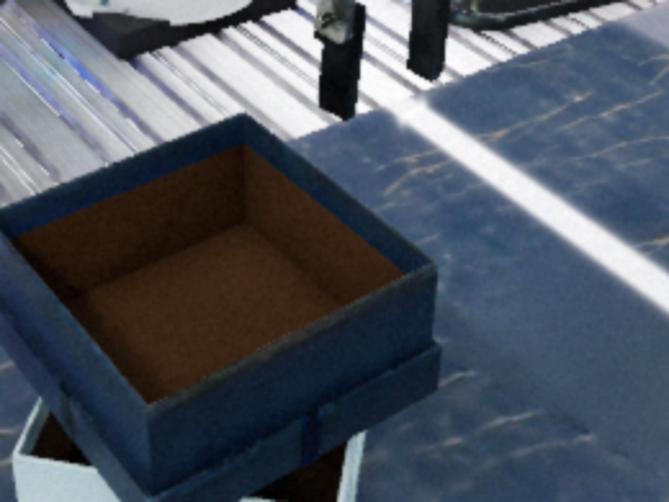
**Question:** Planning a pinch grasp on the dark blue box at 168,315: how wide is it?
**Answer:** 156 mm.

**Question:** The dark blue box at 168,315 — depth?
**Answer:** 612 mm.

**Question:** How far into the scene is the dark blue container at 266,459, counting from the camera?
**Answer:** 522 mm.

